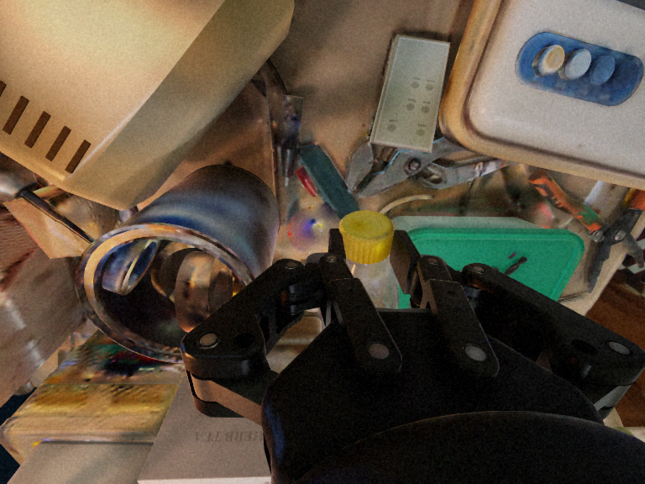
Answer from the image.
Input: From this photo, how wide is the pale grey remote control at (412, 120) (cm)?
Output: It measures about 5 centimeters.
